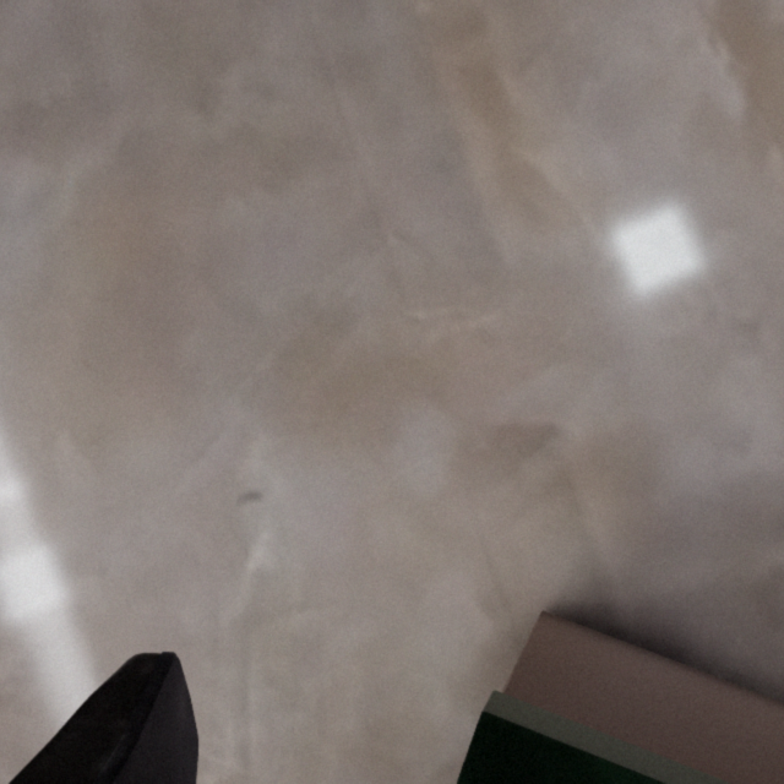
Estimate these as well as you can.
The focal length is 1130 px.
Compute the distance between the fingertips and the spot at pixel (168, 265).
16.0 cm
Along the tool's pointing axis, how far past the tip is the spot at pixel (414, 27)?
16.5 cm
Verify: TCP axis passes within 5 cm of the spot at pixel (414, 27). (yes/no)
Yes
